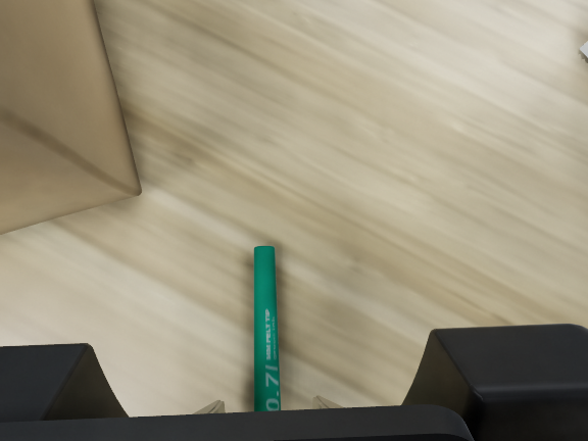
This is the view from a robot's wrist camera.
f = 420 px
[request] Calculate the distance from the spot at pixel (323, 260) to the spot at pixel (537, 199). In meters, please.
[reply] 0.096 m
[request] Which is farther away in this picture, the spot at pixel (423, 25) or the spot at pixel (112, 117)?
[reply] The spot at pixel (423, 25)
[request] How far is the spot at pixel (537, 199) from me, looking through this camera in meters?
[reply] 0.185 m
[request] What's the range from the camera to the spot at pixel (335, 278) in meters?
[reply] 0.175 m
